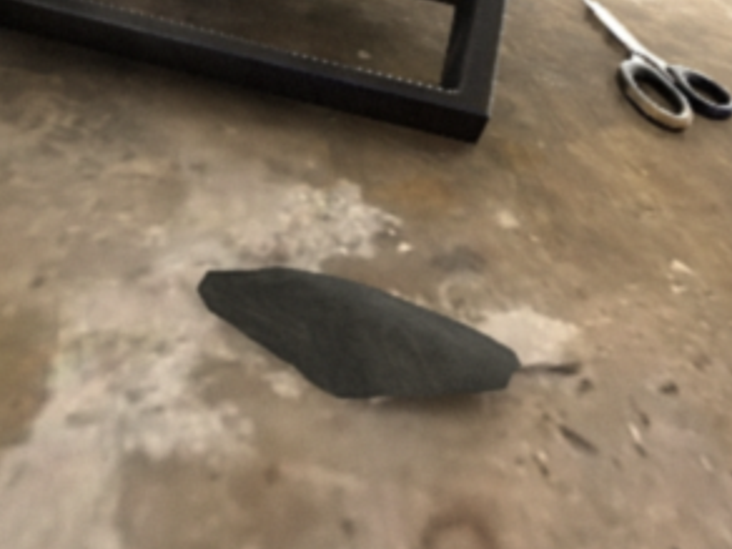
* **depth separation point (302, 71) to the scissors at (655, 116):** 6.7 centimeters
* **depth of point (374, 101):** 28.7 centimeters
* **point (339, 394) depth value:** 19.4 centimeters
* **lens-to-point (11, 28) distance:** 29.8 centimeters
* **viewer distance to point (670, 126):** 34.3 centimeters
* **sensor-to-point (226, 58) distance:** 28.1 centimeters
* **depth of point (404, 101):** 28.2 centimeters
